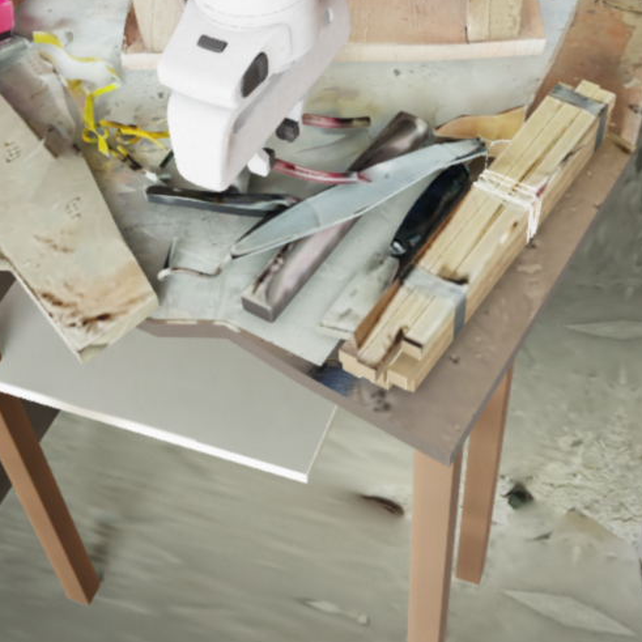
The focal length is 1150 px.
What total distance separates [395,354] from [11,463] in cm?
72.8

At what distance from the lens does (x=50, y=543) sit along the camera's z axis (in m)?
1.53

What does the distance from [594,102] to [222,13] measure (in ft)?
1.08

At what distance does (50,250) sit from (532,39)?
18.28 inches

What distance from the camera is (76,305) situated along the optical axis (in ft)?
2.83

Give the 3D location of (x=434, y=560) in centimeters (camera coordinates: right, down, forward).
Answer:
(11.1, 23.3, 112.1)

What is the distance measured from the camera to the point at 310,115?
0.97m

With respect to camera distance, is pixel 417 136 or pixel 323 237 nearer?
pixel 323 237

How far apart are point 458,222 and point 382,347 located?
129mm

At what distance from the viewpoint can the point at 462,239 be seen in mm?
848

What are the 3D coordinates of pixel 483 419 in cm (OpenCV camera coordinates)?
(18.8, 11.4, 133.8)

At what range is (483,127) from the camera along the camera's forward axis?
96.2 centimetres

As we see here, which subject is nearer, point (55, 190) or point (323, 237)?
point (323, 237)

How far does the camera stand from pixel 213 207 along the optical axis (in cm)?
91.4

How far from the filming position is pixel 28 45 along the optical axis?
3.541ft

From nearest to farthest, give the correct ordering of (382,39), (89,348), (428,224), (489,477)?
(89,348), (428,224), (382,39), (489,477)

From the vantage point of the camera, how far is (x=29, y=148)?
975 mm
